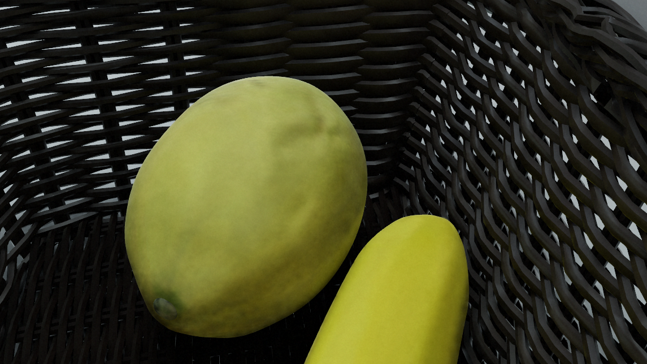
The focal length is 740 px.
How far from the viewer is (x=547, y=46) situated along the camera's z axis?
7.37 inches

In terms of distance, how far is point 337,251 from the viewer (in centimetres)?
19.5

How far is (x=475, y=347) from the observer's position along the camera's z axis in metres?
0.199

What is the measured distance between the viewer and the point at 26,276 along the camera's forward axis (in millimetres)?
243

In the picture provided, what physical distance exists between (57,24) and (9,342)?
0.097 m

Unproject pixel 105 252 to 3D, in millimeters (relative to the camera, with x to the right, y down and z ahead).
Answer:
(-72, 23, 244)

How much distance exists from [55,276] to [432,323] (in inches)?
5.08

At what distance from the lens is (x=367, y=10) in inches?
9.51

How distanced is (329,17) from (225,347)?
110 mm

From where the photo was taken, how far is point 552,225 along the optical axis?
0.560ft

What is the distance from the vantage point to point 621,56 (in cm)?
14.9

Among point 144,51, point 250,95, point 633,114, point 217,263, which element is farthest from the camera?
point 144,51

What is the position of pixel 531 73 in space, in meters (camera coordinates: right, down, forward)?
(0.055, -0.029, 0.193)

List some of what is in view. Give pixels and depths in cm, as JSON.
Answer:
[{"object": "pale yellow oval fruit", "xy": [229, 269], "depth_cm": 17.3}]

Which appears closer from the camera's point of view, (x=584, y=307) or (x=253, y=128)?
(x=584, y=307)

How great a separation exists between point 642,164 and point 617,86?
18 millimetres

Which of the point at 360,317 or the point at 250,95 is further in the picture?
the point at 250,95

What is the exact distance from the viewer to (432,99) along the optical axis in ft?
0.803
